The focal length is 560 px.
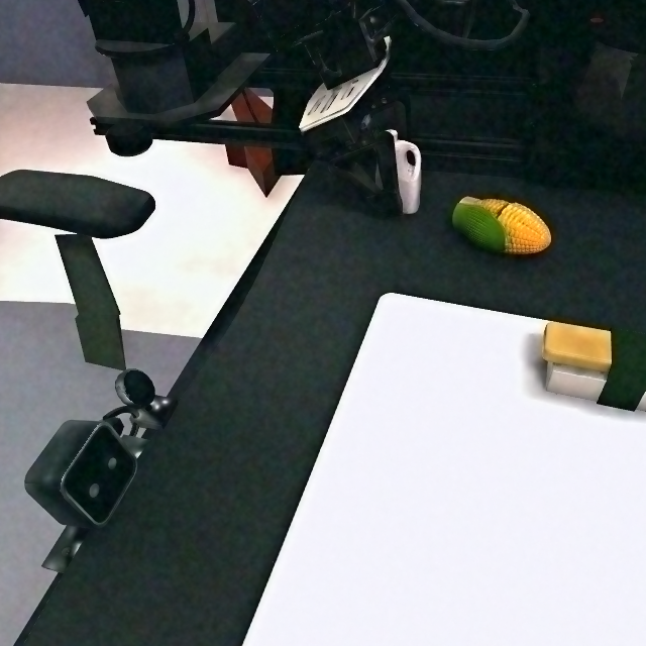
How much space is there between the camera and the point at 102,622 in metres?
0.27

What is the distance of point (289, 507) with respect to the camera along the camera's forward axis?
12.07 inches

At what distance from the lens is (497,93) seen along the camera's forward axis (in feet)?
2.17

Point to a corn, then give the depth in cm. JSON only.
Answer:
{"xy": [494, 230], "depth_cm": 43.1}

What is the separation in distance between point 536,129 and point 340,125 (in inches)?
8.88

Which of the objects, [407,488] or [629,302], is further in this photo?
[629,302]

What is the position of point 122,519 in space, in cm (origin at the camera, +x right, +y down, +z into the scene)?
(-11.1, 10.8, 30.8)

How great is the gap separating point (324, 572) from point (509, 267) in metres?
0.28

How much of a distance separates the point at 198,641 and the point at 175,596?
26mm

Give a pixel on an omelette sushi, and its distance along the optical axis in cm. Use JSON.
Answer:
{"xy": [596, 375], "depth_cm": 32.4}

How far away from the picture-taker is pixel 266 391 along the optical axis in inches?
14.43

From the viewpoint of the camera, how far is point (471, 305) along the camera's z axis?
412 mm

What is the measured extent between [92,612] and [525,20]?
1.351 ft

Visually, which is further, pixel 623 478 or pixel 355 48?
pixel 355 48

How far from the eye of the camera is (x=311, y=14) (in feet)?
1.33

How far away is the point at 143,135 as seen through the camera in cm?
62.4

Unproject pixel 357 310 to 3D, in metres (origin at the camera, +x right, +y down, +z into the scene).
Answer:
(0.026, -0.009, 0.416)

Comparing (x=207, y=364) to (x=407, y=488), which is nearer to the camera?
(x=407, y=488)

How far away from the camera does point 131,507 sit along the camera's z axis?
31.3 cm
